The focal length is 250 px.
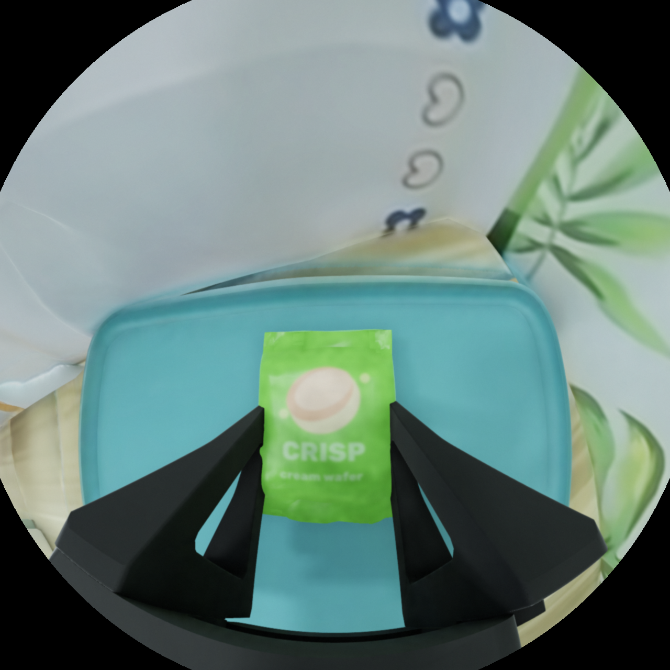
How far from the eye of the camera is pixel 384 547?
0.086 meters

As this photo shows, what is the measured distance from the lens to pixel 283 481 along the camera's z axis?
74mm

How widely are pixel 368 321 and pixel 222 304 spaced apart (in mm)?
78

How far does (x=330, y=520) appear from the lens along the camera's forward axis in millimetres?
72

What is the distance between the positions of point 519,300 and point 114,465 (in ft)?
0.880

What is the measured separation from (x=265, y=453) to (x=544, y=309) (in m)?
0.159

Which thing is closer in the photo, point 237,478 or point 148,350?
point 237,478

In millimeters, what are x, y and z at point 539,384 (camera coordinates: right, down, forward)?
(116, 28, 107)

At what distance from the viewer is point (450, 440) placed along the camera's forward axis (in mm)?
102

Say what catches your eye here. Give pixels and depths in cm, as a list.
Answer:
- green cookie packet (327, 400): 8.1 cm

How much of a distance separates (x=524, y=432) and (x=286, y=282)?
0.485 feet

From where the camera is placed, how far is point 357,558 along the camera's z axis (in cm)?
8.4

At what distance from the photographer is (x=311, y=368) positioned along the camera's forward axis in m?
0.085

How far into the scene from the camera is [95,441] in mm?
103

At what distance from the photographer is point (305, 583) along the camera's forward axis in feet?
0.261

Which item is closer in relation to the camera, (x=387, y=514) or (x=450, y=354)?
(x=387, y=514)

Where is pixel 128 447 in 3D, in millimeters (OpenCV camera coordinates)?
(-124, 68, 104)

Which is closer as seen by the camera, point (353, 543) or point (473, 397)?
point (353, 543)
